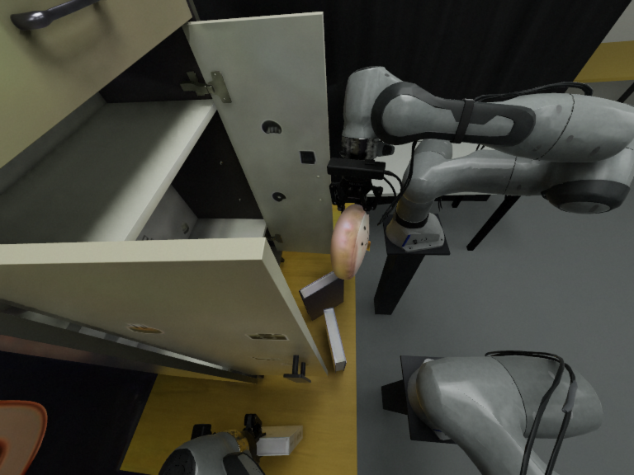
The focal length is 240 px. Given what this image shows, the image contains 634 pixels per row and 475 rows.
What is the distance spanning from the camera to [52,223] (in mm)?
356

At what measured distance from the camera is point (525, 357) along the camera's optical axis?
394mm

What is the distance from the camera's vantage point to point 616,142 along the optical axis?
0.378 m

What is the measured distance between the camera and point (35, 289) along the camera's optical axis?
0.178 meters

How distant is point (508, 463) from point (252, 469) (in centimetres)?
37.6

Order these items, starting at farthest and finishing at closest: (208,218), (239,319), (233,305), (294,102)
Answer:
(208,218) > (294,102) > (239,319) > (233,305)

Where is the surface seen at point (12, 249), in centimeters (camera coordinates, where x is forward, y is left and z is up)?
(15.1, 19.4, -0.8)

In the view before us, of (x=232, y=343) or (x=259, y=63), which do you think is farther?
(x=259, y=63)

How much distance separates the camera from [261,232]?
0.880 metres

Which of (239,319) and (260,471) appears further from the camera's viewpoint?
(260,471)

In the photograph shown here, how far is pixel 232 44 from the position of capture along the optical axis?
0.437m

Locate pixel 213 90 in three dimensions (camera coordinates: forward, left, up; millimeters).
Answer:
(504, 222, 315)

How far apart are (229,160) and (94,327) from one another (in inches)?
21.05

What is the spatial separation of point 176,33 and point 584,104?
2.382 ft

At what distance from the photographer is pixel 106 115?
0.543m

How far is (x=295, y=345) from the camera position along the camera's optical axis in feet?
1.113

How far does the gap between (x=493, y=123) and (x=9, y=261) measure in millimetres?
569
